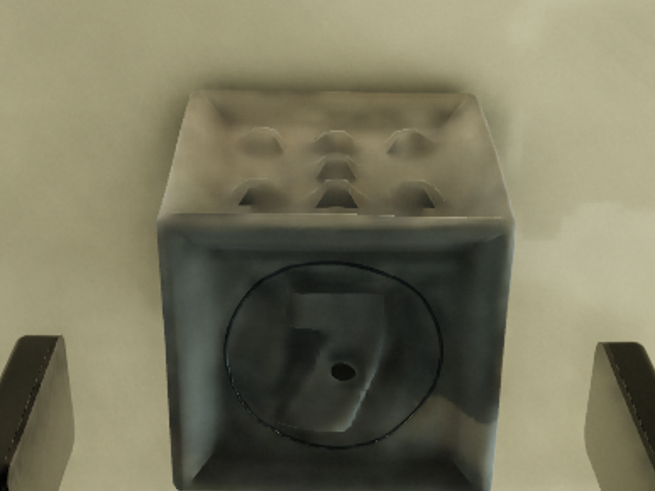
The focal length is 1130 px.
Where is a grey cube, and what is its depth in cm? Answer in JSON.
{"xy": [342, 368], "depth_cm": 22.9}
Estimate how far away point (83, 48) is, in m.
0.215
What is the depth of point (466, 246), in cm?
17.5
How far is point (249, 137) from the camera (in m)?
0.204
